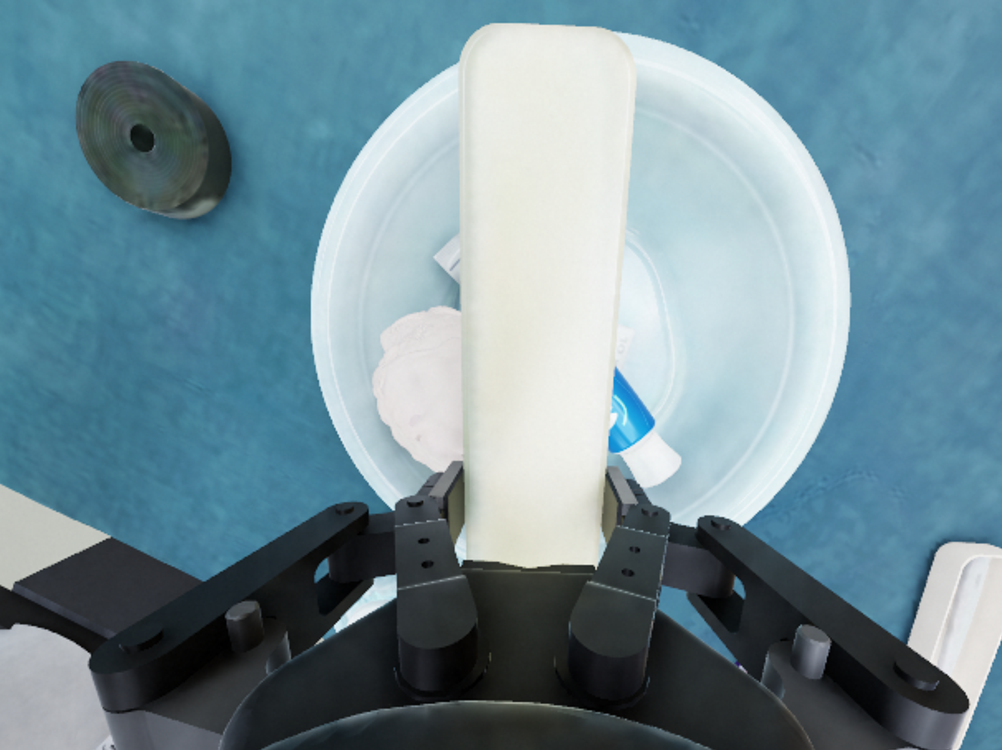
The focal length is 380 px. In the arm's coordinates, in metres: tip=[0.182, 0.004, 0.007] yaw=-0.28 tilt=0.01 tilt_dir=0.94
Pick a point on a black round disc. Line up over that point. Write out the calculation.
Black round disc: at (156, 159)
Going straight down, the gripper lands at: (534, 472)
Gap right in the image ≈ -0.239 m
Gap up in the image ≈ 0.158 m
Image right, in the arm's axes = (cos(yaw), sin(yaw)) = (cos(-0.28), sin(-0.28)) = (0.961, -0.276)
Image up, in the arm's axes = (-sin(yaw), cos(yaw)) = (0.276, 0.961)
Move = gap right × image right + gap up × image up = -0.239 × (0.961, -0.276) + 0.158 × (0.276, 0.961) = (-0.186, 0.218) m
Target = tip + move = (0.182, 0.004) + (-0.186, 0.218) = (-0.004, 0.222) m
Distance to move = √((-0.186)² + 0.218²) = 0.287 m
Lined up to begin with (within 0.02 m)? 0.287 ≥ 0.02, so no
